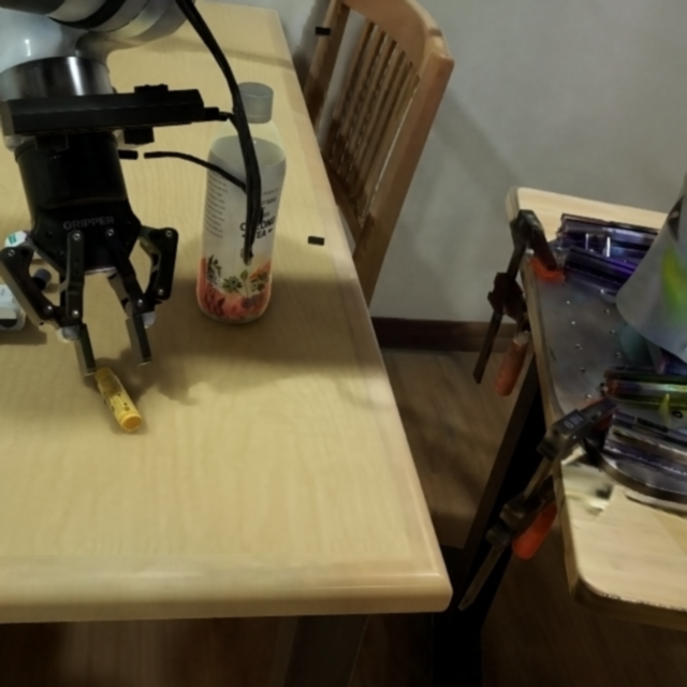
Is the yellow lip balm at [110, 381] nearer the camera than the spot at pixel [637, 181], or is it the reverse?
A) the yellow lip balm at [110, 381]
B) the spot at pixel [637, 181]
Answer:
A
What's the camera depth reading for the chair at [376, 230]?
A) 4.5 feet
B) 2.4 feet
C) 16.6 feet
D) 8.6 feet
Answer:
A
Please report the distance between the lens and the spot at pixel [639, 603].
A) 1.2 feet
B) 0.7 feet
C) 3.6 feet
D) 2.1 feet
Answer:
D
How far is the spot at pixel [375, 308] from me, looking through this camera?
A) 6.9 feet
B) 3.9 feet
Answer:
A
